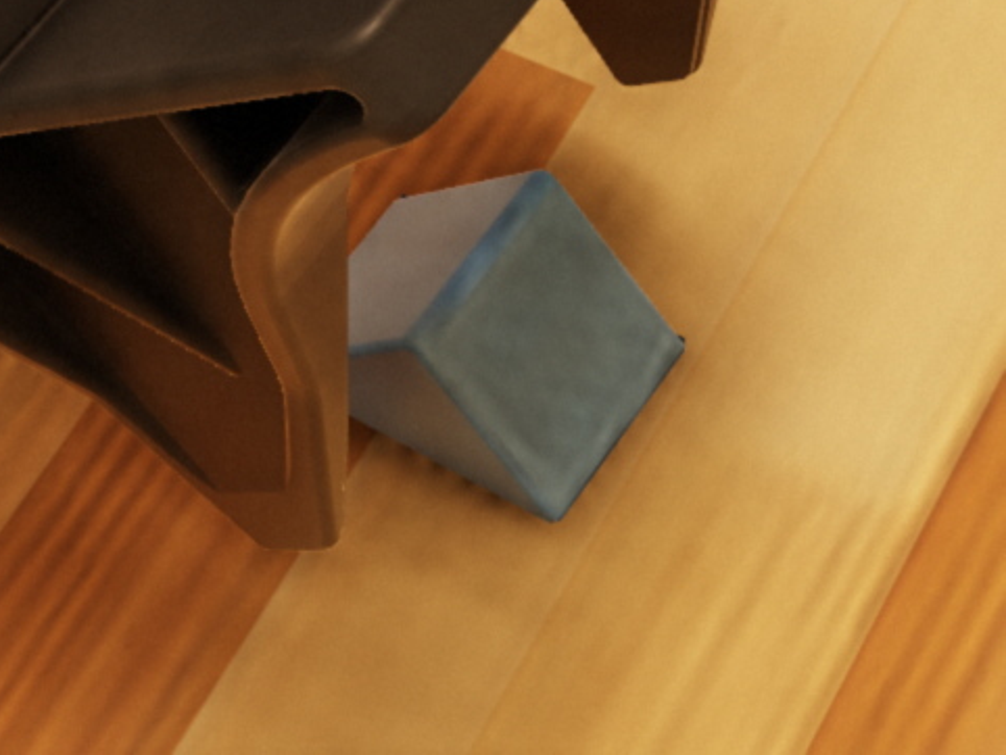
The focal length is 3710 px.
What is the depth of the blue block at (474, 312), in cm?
44.7
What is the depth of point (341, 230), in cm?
34.4
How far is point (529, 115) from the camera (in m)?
0.451
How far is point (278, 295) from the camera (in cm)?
33.6
